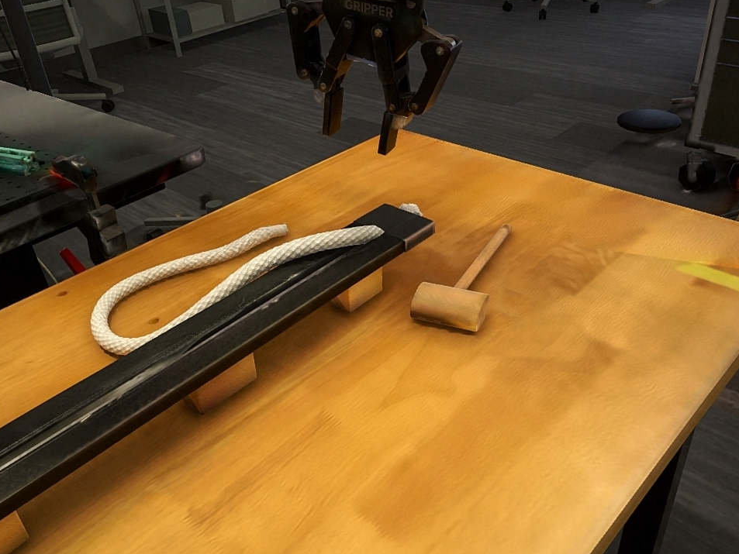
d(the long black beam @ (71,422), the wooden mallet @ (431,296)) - 31.6 cm
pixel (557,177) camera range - 85.7 cm
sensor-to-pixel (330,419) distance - 52.5 cm
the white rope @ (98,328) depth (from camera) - 62.5 cm
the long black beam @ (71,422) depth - 47.4 cm
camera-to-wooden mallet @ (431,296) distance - 60.6 cm
